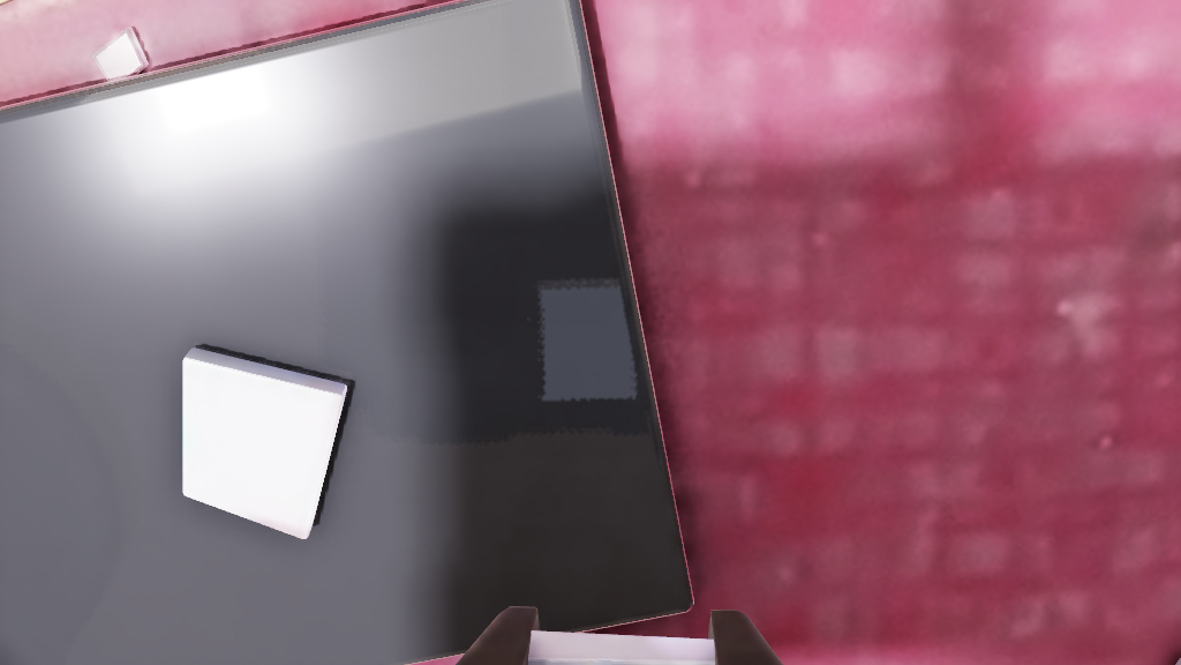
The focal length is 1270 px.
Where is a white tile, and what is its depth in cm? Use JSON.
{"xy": [277, 473], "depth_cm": 15.1}
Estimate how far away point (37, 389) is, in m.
0.150
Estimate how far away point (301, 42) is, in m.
0.138
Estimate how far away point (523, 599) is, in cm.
16.2
